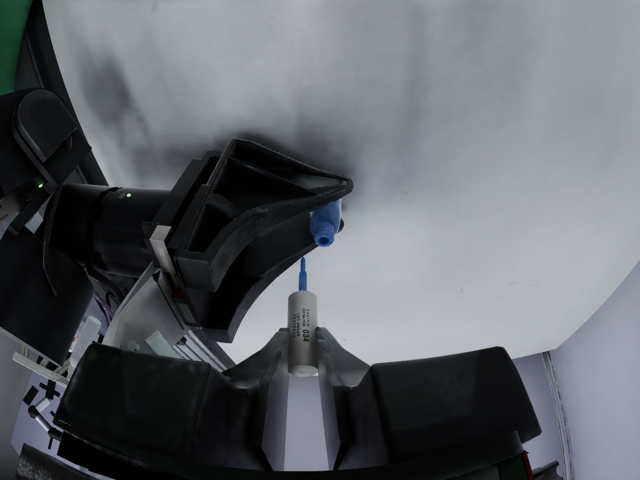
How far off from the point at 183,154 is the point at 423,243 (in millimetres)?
216

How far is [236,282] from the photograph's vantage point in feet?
0.544

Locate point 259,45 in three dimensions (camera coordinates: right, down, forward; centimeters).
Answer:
(-3.6, -11.5, 13.8)

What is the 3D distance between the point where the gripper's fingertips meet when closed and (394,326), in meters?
0.257

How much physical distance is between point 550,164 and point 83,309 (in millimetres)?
353

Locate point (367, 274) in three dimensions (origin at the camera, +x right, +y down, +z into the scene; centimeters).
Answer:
(4.8, 3.4, 28.0)

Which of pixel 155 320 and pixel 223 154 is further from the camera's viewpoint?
pixel 223 154

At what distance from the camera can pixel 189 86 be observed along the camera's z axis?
0.507 ft

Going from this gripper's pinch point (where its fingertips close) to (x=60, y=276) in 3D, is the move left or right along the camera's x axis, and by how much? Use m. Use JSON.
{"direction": "left", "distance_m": 0.132}

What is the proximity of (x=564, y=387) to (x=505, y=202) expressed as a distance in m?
0.573

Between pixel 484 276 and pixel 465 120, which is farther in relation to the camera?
pixel 484 276

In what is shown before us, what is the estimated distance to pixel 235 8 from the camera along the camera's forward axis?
12.0 cm

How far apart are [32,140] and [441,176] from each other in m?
0.262

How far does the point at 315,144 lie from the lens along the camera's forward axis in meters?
0.185

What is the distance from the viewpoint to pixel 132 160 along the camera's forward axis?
0.194 metres

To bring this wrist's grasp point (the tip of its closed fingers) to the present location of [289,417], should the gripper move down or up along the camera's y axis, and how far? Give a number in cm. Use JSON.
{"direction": "down", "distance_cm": 32.4}

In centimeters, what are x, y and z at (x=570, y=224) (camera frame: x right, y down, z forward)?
(26.4, -1.6, 21.7)

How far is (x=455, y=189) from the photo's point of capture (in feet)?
0.668

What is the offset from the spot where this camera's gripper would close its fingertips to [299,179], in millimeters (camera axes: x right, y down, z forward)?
(-5, -82, 45)

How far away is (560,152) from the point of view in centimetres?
16.6

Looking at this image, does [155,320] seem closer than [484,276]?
Yes

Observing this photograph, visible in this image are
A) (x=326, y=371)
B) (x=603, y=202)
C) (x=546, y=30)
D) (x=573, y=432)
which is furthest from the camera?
(x=573, y=432)

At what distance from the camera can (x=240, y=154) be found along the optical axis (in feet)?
0.570

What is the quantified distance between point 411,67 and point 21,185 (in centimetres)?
23.0

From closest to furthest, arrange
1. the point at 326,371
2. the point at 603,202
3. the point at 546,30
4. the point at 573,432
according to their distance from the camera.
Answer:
the point at 326,371
the point at 546,30
the point at 603,202
the point at 573,432

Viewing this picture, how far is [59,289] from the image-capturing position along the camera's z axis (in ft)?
0.330

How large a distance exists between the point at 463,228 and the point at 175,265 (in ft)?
0.741
